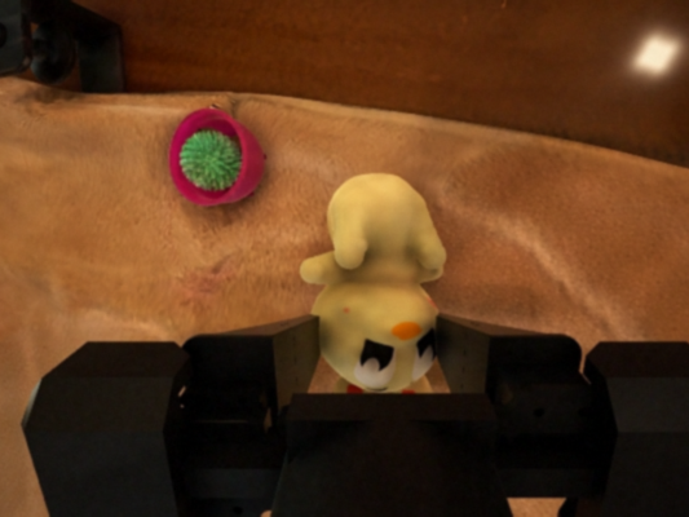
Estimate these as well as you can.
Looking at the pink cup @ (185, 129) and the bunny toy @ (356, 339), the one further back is the pink cup.
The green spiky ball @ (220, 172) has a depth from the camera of 27.6 cm.
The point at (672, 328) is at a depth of 21.1 cm.
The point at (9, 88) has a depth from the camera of 35.4 cm.
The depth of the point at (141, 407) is 10.9 cm.
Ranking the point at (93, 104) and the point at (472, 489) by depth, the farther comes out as the point at (93, 104).
